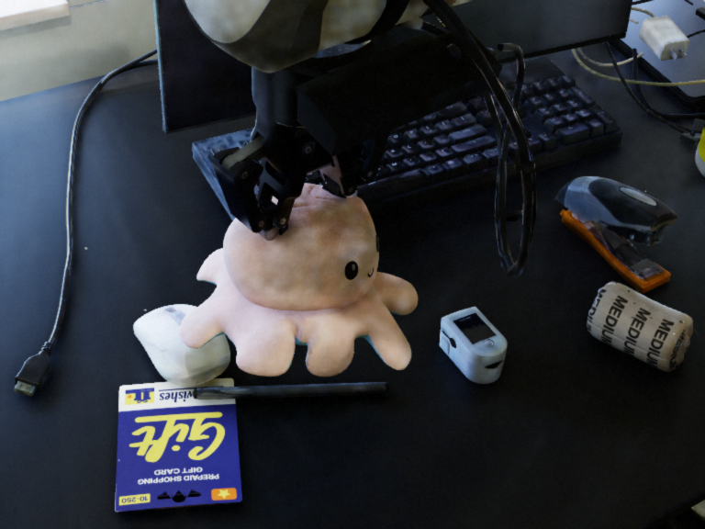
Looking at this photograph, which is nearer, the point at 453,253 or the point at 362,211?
the point at 362,211

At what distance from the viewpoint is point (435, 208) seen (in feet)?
3.63

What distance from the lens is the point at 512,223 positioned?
3.583ft

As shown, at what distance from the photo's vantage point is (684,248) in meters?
1.07

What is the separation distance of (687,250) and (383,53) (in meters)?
0.53

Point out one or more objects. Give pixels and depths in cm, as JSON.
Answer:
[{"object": "blue gift card", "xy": [207, 464], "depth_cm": 83.2}, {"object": "beige printed bandage roll", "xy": [634, 313], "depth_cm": 92.5}]

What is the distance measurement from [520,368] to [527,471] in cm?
11.2

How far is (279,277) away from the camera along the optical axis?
30.25 inches

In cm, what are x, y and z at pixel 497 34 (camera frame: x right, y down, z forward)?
(14.9, -23.7, 113.6)

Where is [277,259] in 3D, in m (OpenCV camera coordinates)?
(-0.052, -0.004, 0.768)

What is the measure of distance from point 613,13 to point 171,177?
20.06 inches

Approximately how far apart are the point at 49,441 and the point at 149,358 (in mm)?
113

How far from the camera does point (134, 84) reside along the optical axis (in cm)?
126.6

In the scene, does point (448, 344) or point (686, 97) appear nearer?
point (448, 344)

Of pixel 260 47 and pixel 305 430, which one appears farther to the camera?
pixel 305 430

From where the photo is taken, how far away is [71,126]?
1193mm

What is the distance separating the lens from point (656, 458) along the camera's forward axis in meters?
0.86

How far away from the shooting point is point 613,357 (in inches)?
37.39
